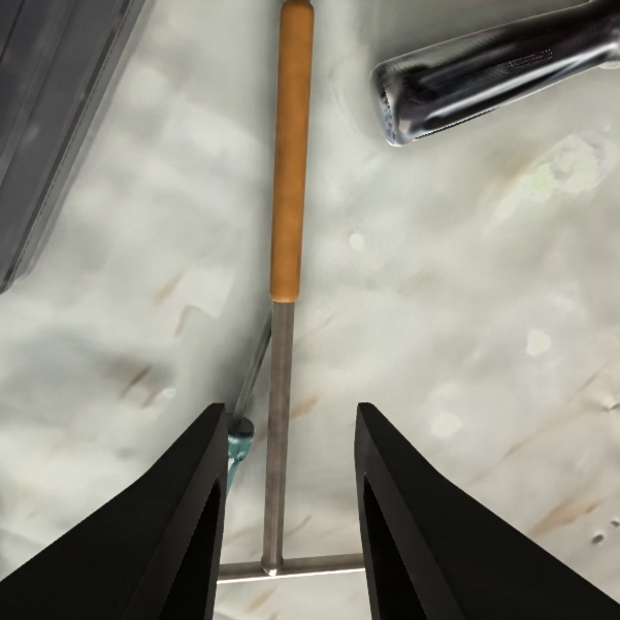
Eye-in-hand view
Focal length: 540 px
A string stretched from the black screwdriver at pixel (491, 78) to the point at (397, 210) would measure 54 mm.
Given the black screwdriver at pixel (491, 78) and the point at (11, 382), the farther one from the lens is the point at (11, 382).
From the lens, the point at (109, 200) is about 194 mm away.
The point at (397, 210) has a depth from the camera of 199 mm.
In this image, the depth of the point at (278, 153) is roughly 176 mm.
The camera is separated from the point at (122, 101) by 184 mm.
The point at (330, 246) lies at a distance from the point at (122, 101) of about 88 mm.
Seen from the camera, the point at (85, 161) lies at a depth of 190 mm.
